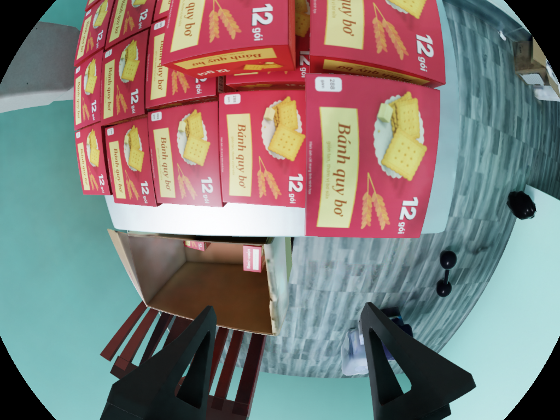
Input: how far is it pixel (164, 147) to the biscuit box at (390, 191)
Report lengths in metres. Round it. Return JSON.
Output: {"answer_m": 0.22}
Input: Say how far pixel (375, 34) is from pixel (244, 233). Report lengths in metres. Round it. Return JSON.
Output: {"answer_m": 0.34}
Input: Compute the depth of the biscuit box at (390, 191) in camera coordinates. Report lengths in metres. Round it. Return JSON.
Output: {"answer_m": 0.13}
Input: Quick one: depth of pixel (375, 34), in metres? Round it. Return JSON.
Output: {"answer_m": 0.09}
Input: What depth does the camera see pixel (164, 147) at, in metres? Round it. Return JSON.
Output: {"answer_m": 0.20}
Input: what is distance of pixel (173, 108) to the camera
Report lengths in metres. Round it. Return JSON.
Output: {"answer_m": 0.18}
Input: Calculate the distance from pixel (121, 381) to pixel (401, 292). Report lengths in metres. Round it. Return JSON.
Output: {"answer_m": 1.72}
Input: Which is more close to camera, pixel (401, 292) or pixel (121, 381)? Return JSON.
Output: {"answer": "pixel (121, 381)"}
